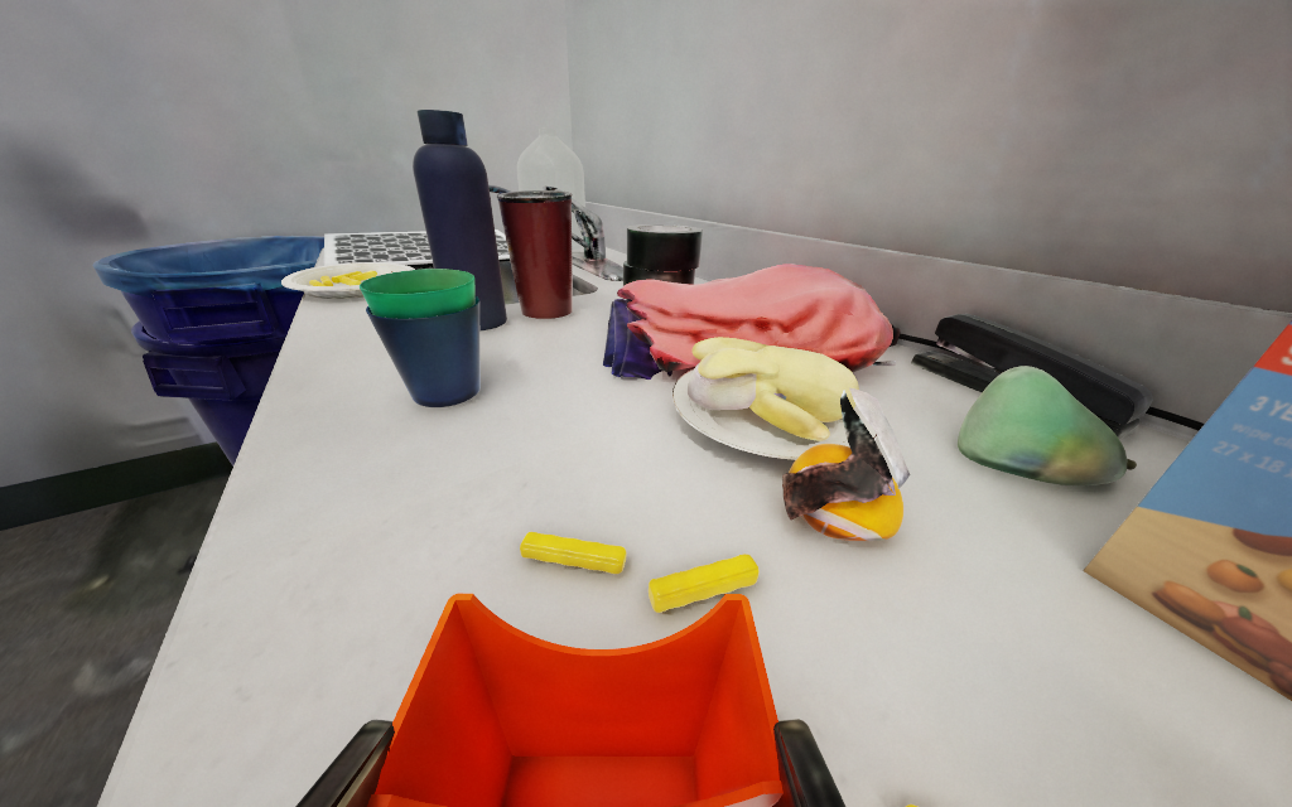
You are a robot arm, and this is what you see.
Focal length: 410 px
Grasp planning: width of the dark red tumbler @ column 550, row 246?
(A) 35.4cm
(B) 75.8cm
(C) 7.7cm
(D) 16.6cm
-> (C) 7.7cm
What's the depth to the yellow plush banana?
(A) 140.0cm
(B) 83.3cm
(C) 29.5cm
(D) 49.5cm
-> (C) 29.5cm
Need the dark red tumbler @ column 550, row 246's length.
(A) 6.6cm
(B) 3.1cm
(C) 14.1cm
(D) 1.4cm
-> (C) 14.1cm
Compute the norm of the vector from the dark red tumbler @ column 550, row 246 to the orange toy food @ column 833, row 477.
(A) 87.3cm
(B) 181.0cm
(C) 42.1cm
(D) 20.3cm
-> (C) 42.1cm
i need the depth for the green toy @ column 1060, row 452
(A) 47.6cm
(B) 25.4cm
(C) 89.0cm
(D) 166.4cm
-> (B) 25.4cm
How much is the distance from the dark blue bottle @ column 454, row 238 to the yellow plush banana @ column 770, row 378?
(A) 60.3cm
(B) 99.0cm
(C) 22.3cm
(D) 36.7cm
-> (D) 36.7cm
